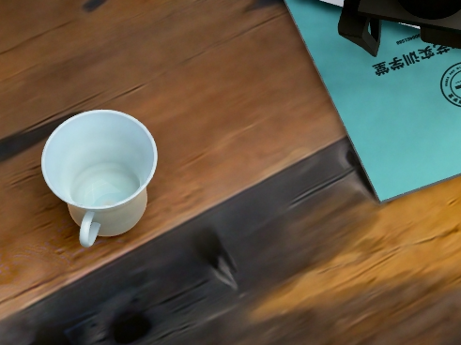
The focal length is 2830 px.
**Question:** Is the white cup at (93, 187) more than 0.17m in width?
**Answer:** no

